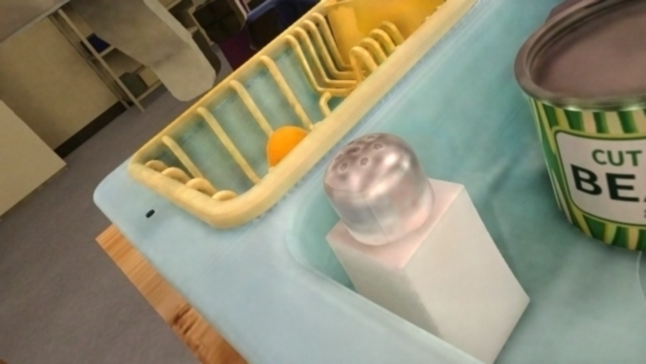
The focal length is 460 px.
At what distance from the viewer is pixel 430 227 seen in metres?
0.11

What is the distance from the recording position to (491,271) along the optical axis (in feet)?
0.43

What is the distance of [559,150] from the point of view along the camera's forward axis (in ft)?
0.45

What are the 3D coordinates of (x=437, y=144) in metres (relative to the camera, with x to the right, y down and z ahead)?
(0.047, -0.015, 0.187)

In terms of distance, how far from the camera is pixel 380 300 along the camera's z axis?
13.2 centimetres

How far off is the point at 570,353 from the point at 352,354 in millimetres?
72

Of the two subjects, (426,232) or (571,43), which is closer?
(426,232)

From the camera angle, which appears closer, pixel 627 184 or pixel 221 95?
pixel 627 184

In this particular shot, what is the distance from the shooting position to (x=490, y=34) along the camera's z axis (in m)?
0.20

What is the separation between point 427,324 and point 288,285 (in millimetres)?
38

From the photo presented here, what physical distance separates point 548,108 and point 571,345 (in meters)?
0.07

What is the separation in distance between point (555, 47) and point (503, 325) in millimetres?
90

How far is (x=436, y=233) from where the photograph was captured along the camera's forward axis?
11.3 centimetres

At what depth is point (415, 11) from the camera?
24.4cm

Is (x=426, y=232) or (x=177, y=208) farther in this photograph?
(x=177, y=208)

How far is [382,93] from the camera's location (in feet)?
0.57

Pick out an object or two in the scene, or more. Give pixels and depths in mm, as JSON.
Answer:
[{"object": "yellow dish rack", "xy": [373, 47], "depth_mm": 245}]

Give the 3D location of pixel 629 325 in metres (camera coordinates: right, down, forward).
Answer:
(0.084, 0.039, 0.125)
